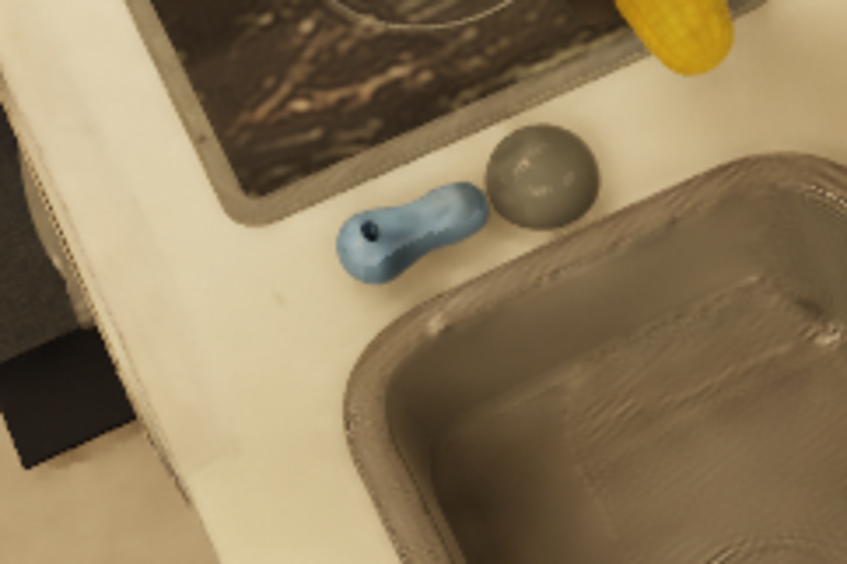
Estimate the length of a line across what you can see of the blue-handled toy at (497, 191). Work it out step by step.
Real size ≈ 8.3 cm
Edge pixels: (336, 242), (598, 160)
Size in the image = √((598 - 336)² + (242 - 160)²) = 275 px
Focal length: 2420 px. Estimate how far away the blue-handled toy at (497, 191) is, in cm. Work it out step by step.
Distance from the camera = focal length × real size / size in the image = 2420 × 8.3 / 275 = 73.0 cm
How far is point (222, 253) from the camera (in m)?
0.743
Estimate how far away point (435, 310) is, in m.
0.724
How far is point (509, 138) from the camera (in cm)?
74.3
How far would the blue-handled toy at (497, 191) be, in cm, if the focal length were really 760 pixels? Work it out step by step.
Distance from the camera = focal length × real size / size in the image = 760 × 8.3 / 275 = 22.9 cm
